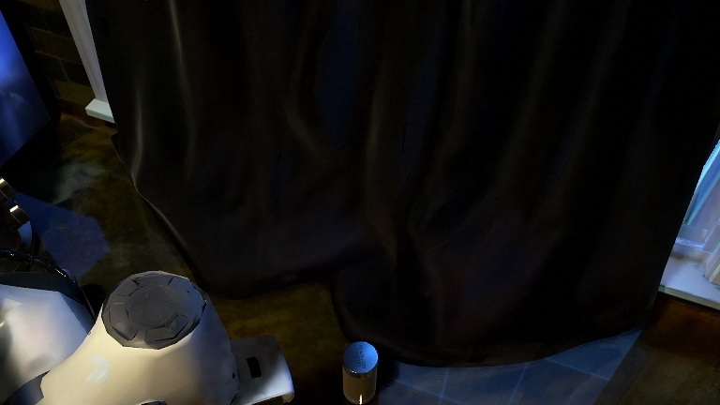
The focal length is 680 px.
| closer to viewer point (220, 130) vs the seasoning container at (366, 386) | the seasoning container at (366, 386) |
| more distant of point (33, 224) / point (277, 372) | point (33, 224) |
| additional distance point (310, 297) beyond point (62, 355) | 49.0 cm |
| the seasoning container at (366, 386) ↔ point (220, 130) distance | 41.5 cm |
| camera depth of point (419, 26) | 75.7 cm |
| measured depth of point (583, 249) | 89.3 cm |
